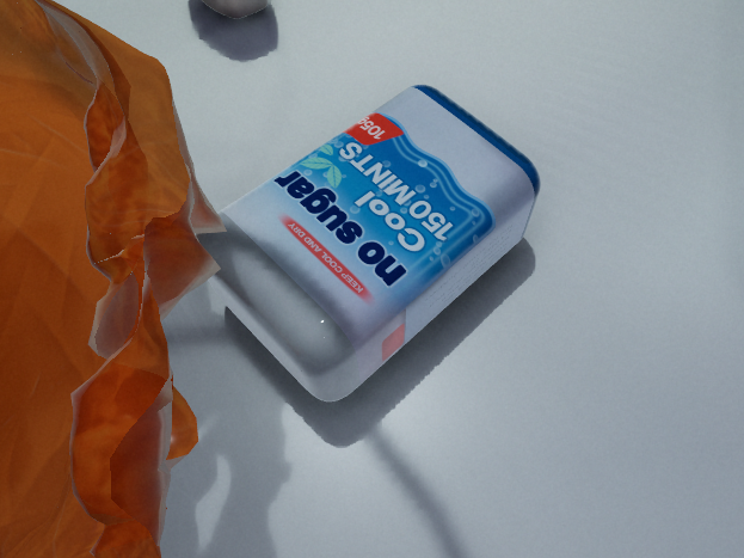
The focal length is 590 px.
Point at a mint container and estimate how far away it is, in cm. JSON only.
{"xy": [425, 195], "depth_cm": 17.2}
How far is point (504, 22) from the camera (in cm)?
27.0
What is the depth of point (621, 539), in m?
0.170
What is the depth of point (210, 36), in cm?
25.7
